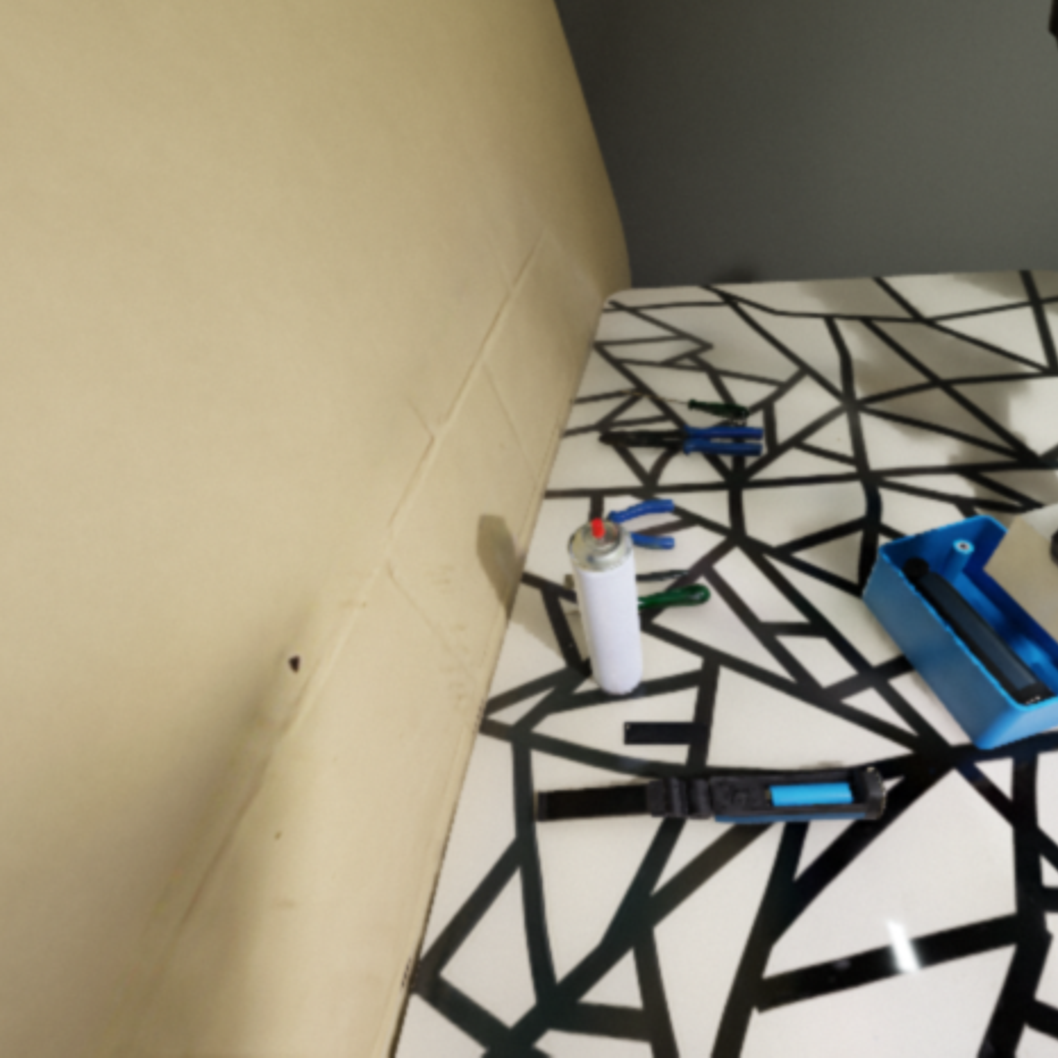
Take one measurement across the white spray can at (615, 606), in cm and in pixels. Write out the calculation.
Physical size ≈ 5.1 cm
Opposite edges: (579, 609), (637, 605)
Apparent size = √((637 - 579)² + (609 - 605)²) = 58 px
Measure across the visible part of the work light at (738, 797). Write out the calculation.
Physical size ≈ 29.3 cm
Opposite edges: (538, 806), (887, 792)
Apparent size = √((887 - 538)² + (806 - 792)²) = 349 px
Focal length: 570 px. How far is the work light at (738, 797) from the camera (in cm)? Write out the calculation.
Depth = focal length × physical size / apparent size = 570 × 29.3 / 349 = 47.9 cm
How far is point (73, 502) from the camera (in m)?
0.28
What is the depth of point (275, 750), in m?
0.36
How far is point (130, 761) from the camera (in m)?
0.29
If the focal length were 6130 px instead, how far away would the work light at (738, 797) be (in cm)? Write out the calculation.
Depth = focal length × physical size / apparent size = 6130 × 29.3 / 349 = 514.6 cm
